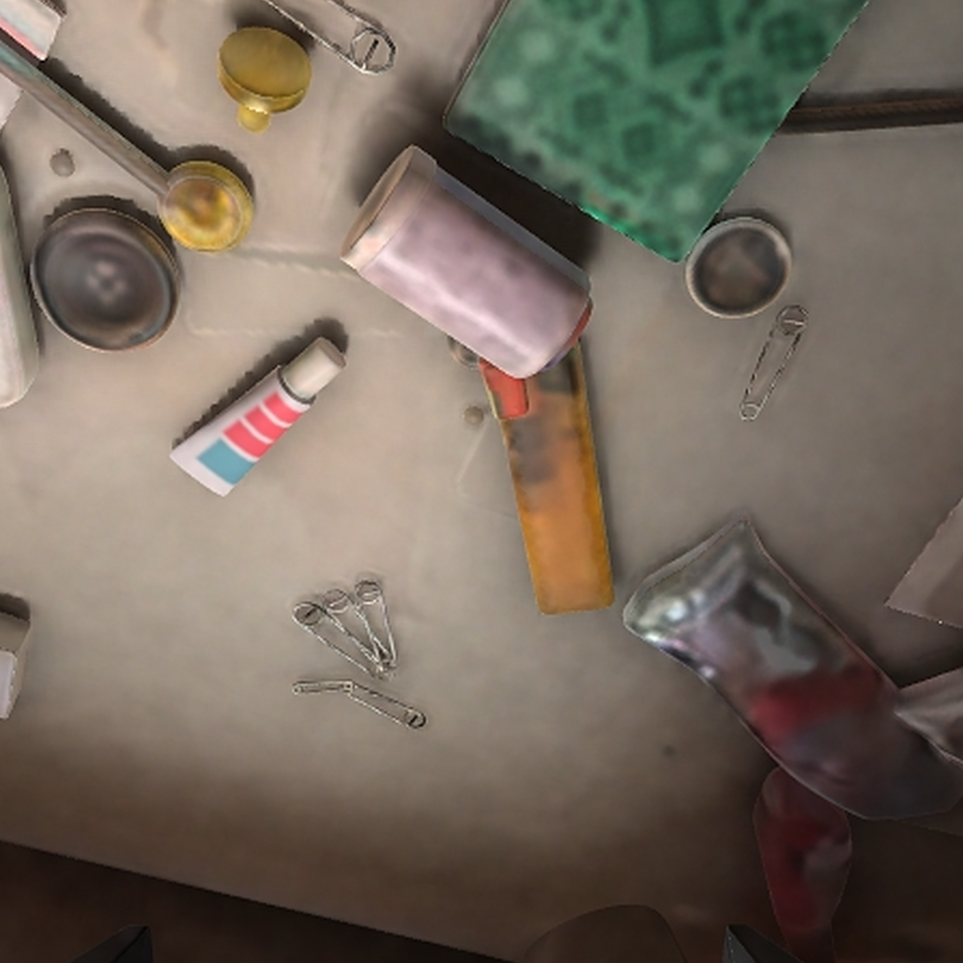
Input: Length of the lilac thread spool at pixel <461, 233> (longest side) in cm? Just the number.
Output: 5.1
Input: Before I do anything, I need to know how wide the lilac thread spool at pixel <461, 233> is. Give it in cm. Just the number.
Output: 2.6
Input: Is it the lilac thread spool at pixel <461, 233> or the orange bar that's closer to the camera?
Output: lilac thread spool
Input: How far does the camera sit from the green patterned pack in cm? Just the number.
Output: 23.8
